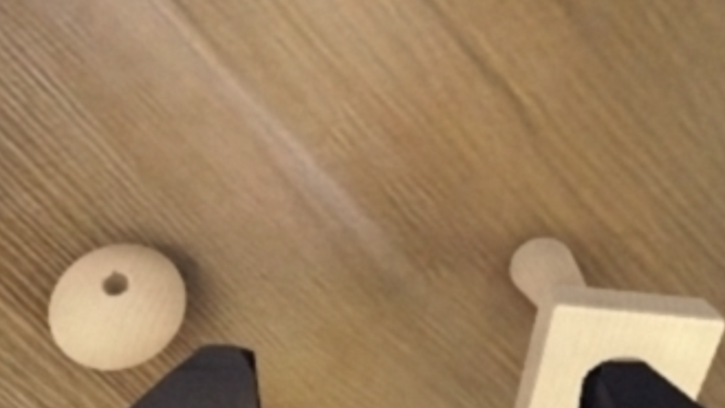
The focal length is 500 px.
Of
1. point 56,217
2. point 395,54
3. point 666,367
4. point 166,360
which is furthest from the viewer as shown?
point 166,360

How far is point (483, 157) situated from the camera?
0.578 ft

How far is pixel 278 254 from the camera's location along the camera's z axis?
0.624ft

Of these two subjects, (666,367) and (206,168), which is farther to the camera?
(206,168)

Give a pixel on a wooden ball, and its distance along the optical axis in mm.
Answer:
(109, 283), 163 mm

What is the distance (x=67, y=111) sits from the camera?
173 mm

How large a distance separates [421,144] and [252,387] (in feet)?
0.39

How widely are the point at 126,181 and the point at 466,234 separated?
4.93 inches

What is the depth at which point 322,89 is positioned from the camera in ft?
0.56

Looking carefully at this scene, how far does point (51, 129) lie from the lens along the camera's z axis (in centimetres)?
17.5

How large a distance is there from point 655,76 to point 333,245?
128mm

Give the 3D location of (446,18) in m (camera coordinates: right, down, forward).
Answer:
(0.028, -0.062, 0.160)

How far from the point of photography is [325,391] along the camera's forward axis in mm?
211

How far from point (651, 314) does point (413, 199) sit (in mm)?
85

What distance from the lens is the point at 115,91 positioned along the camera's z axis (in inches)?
6.71

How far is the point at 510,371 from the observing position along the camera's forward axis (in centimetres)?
20.6

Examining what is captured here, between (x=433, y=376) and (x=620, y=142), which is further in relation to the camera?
(x=433, y=376)

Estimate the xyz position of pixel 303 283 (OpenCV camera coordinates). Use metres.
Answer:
(-0.022, 0.030, 0.194)
